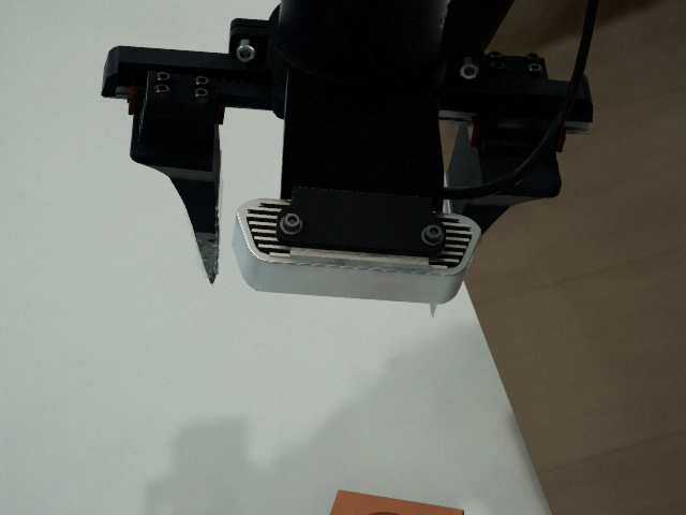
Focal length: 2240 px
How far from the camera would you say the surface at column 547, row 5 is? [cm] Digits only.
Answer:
219.4
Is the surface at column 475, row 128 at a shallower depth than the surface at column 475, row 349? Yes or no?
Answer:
yes
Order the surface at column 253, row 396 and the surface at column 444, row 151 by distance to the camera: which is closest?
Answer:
surface at column 253, row 396
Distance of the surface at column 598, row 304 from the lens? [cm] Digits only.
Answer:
193.4
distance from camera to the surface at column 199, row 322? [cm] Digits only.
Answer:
98.7
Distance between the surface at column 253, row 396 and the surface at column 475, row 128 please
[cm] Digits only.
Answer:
22.3
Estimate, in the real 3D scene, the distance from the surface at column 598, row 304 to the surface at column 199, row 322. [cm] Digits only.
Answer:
98.9
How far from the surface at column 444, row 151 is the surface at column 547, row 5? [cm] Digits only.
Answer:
21.4
